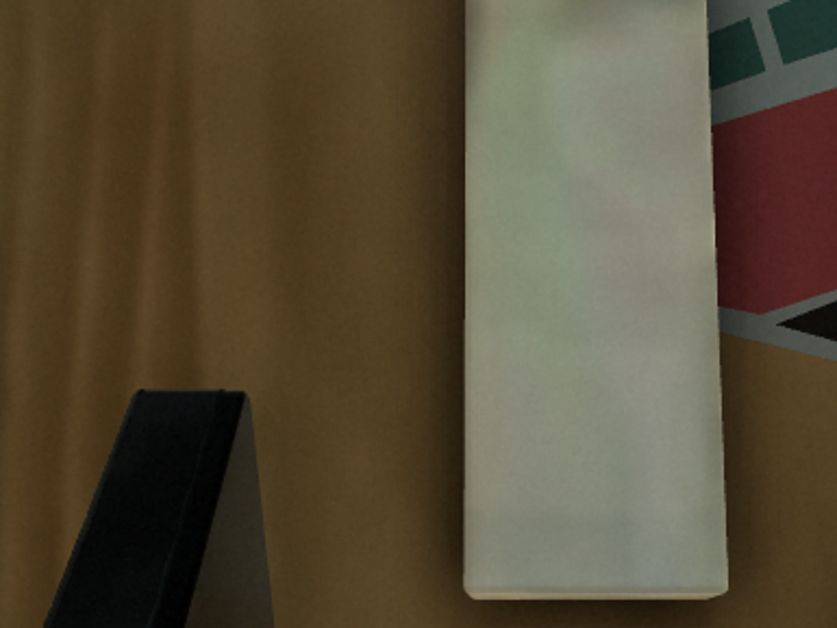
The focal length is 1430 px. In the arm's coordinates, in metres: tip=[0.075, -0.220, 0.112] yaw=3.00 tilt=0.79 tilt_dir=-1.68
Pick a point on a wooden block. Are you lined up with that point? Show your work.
Wooden block: at (546, 40)
Going straight down, the gripper lands at: (561, 549)
Offset right in the picture ~ -0.001 m
Offset up in the picture ~ 0.053 m
Picture right, in the arm's axes = (cos(yaw), sin(yaw)) = (cos(3.00), sin(3.00)) = (-0.990, 0.141)
Picture up, in the arm's axes = (-sin(yaw), cos(yaw)) = (-0.141, -0.990)
Move = offset right * picture right + offset up * picture up = -0.001 * (-0.990, 0.141) + 0.053 * (-0.141, -0.990) = (-0.006, -0.053) m
Goal = tip + move = (0.075, -0.220) + (-0.006, -0.053) = (0.069, -0.273) m
Length of the move = sqrt((-0.006)**2 + (-0.053)**2) = 0.053 m
Lined up (within 0.02 m)? 0.053 >= 0.02, so no
